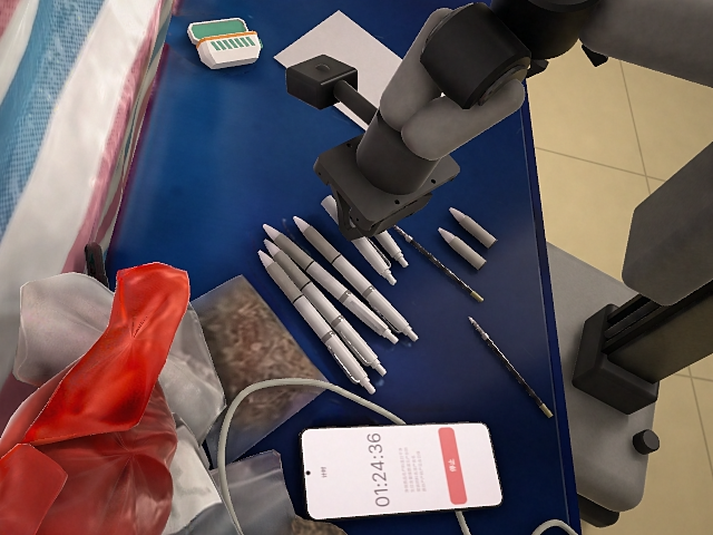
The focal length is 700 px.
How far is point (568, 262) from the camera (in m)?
1.446
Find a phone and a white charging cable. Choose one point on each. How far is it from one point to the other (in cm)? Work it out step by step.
Phone: at (403, 464), depth ≈ 52.8 cm
White charging cable: at (311, 382), depth ≈ 53.5 cm
Difference in the image plane ≈ 9.2 cm
Depth difference = 53.5 - 52.8 = 0.7 cm
Total distance = sqrt(difference in the image plane^2 + depth difference^2) = sqrt(9.2^2 + 0.7^2) = 9.2 cm
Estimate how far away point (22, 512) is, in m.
0.317
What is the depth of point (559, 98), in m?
2.012
